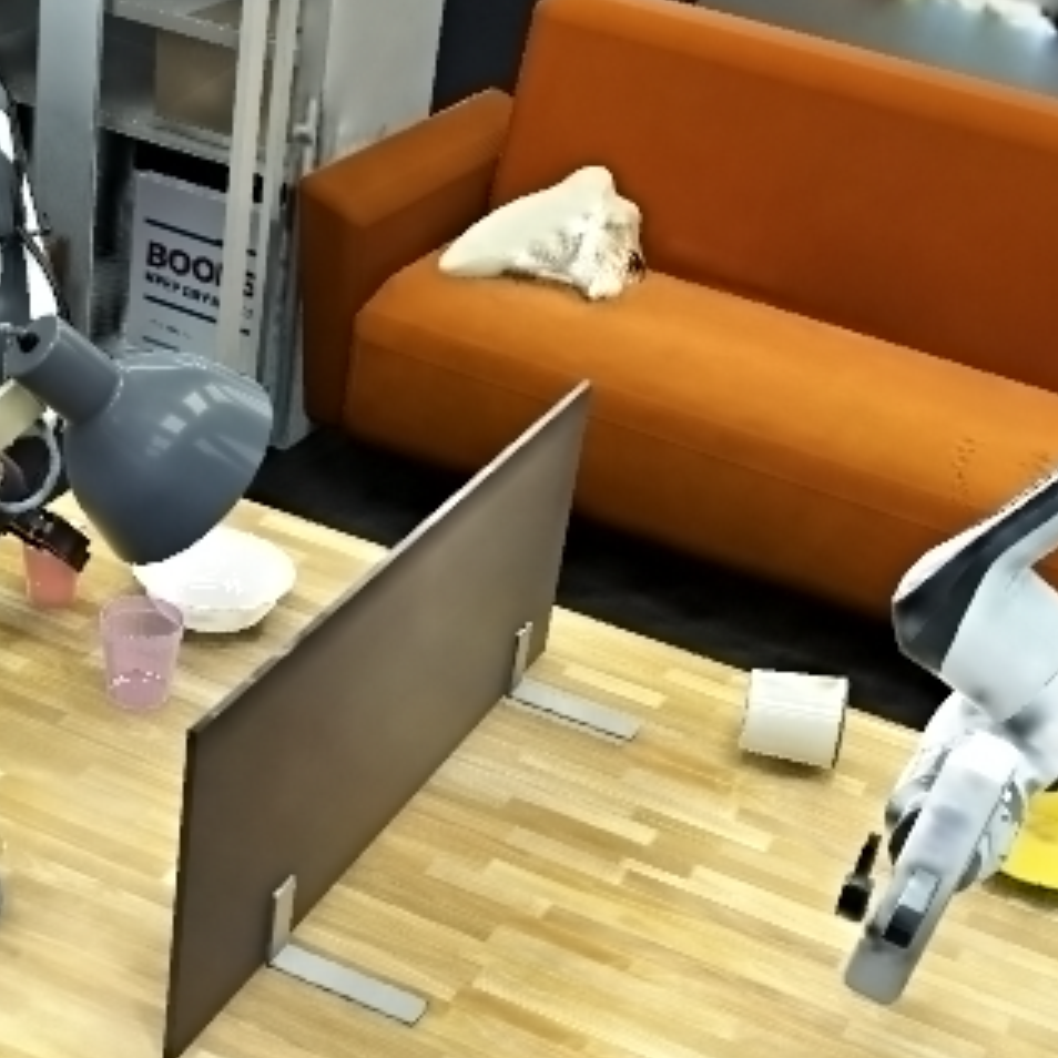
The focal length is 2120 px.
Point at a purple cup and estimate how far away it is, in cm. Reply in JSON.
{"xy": [128, 650], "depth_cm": 186.9}
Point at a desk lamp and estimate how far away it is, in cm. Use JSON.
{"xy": [151, 430], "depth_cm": 141.5}
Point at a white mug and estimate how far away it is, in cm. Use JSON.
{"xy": [796, 716], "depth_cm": 193.5}
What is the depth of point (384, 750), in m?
1.74
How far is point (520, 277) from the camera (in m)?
3.77
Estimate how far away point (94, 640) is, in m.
2.00
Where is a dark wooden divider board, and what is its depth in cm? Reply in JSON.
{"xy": [447, 587], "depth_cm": 175.3}
